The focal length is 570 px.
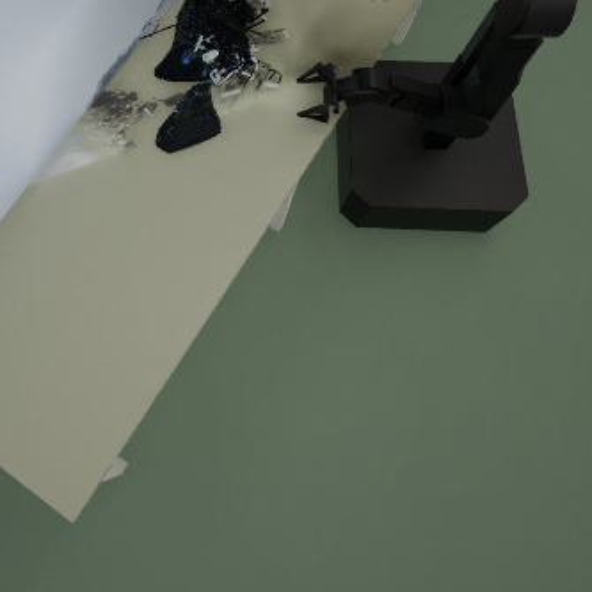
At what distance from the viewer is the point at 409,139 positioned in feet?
6.872

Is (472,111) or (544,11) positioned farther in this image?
(472,111)

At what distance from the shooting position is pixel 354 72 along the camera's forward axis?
141.2cm

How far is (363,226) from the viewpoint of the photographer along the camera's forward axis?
2205 millimetres

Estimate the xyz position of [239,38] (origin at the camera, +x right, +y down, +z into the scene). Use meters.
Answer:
(-0.150, -0.706, 1.490)

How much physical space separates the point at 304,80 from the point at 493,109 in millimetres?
477

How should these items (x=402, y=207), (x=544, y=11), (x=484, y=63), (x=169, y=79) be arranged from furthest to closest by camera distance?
(x=402, y=207) → (x=169, y=79) → (x=484, y=63) → (x=544, y=11)

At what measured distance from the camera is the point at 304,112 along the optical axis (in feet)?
4.688

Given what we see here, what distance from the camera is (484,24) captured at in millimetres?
1635

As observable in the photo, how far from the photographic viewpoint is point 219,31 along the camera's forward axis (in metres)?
1.464

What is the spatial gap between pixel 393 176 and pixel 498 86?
2.166 feet

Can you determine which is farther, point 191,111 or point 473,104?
point 473,104

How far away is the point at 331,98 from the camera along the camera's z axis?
4.590 feet

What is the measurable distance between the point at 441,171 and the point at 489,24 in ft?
1.863

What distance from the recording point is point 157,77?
1463 mm

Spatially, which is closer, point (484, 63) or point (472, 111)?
point (484, 63)

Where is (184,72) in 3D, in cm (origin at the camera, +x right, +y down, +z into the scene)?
(-29.4, -60.0, 144.5)

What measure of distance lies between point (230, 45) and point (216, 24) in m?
0.074

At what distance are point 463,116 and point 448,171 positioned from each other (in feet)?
1.984

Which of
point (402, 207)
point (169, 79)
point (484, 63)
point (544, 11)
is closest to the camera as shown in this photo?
point (544, 11)

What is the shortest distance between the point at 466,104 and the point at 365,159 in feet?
1.893

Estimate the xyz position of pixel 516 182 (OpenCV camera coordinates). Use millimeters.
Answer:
(756, -406, 2108)

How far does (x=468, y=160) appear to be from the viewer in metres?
2.104
